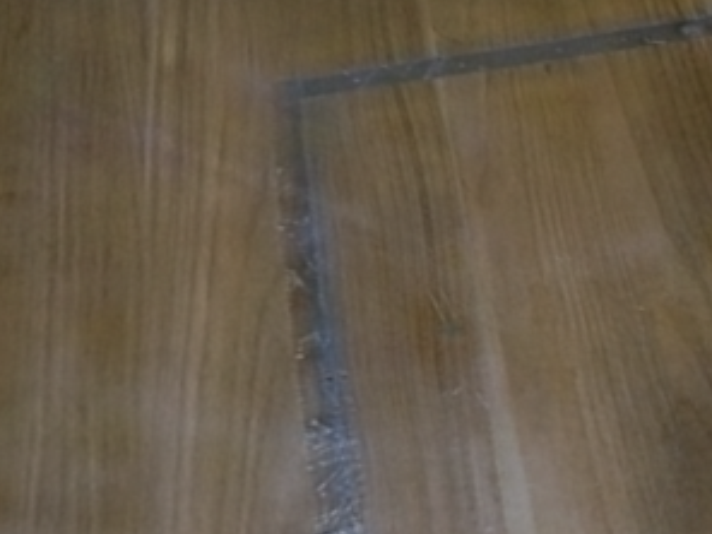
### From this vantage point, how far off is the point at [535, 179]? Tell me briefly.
It's roughly 94.7 centimetres from the lens.

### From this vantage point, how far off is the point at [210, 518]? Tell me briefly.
It's roughly 81.2 centimetres from the lens.

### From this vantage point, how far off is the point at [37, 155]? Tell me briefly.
It's roughly 101.3 centimetres from the lens.

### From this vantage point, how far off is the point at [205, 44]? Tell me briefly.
It's roughly 106.7 centimetres from the lens.

